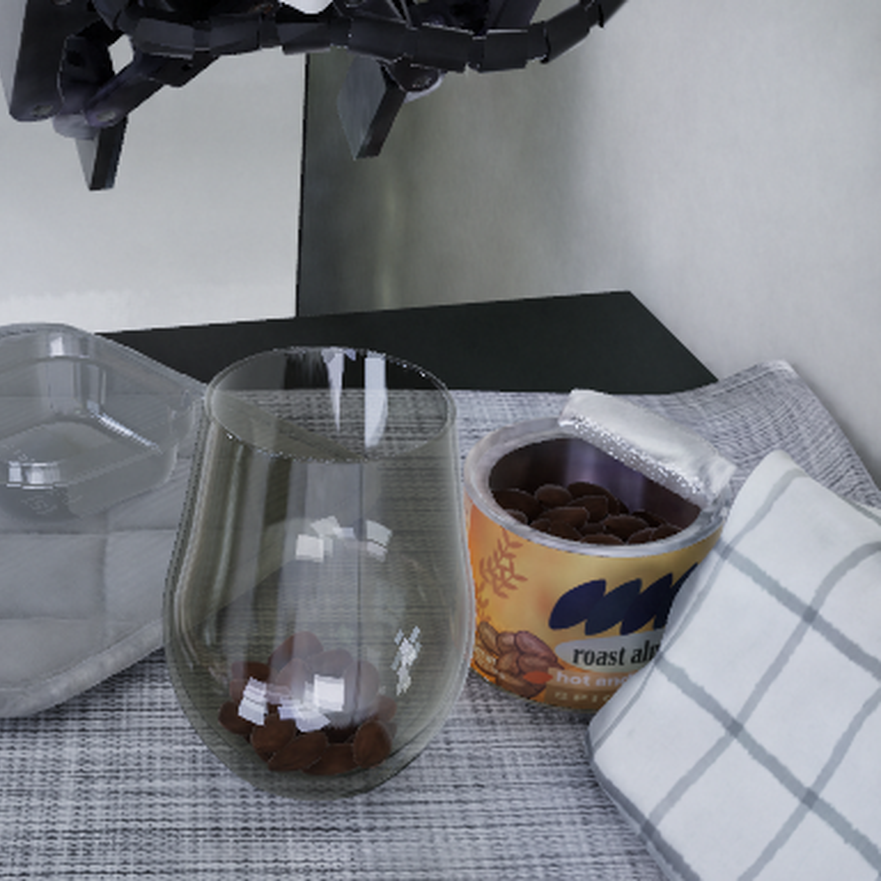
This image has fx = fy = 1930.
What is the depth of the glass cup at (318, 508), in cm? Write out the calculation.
Physical size ≈ 13.0 cm
Opposite edges: (318, 347), (318, 800)
Apparent size = 800 − 347 = 453 px
Depth = focal length × physical size ÷ apparent size = 1930 × 13.0 ÷ 453 = 55.4 cm
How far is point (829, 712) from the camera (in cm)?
52.8
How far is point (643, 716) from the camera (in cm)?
57.8
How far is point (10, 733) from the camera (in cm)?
59.4
